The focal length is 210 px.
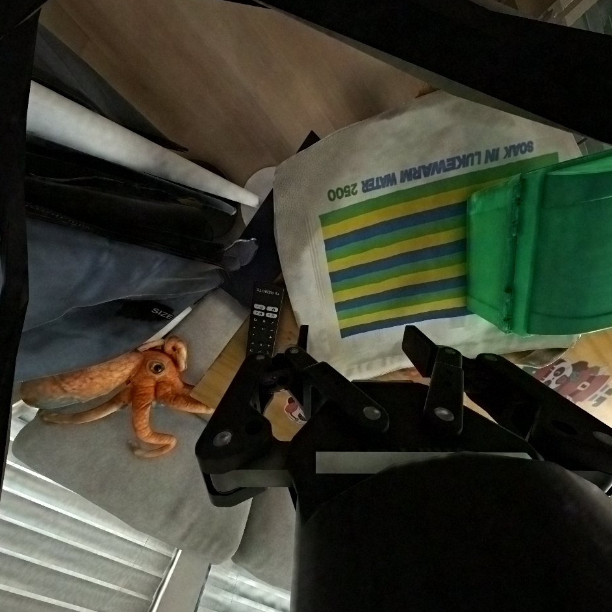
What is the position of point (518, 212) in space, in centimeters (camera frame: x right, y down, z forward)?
(17.0, -7.2, 16.0)

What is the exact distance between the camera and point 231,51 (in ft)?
3.095

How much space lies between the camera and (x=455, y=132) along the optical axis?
0.651 feet

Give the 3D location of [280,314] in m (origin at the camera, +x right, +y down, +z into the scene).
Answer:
(-0.029, 0.015, 0.280)

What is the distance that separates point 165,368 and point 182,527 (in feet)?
1.995

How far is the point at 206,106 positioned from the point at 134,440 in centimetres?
143.4

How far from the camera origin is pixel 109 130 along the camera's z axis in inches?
9.14

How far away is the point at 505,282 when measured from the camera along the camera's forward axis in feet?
0.585

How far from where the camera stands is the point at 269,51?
93.4 centimetres

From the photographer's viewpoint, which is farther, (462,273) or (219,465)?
(462,273)

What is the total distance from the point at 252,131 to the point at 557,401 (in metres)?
1.301

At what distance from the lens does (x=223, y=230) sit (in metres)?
1.134

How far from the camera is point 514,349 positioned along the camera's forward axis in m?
0.259

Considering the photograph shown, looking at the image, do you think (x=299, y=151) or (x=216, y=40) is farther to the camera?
(x=216, y=40)

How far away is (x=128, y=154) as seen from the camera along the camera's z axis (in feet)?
0.843

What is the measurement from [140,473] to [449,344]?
1.110 metres
